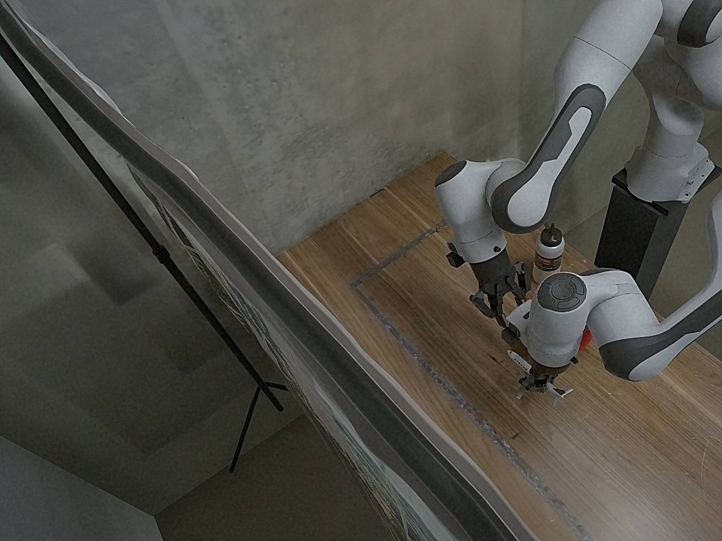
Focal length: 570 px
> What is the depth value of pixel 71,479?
About 1.67 m.
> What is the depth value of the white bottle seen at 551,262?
About 1.29 m.
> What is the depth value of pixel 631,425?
About 1.15 m.
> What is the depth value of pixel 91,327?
About 1.39 m.
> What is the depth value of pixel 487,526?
About 0.27 m.
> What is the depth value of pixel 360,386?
About 0.32 m.
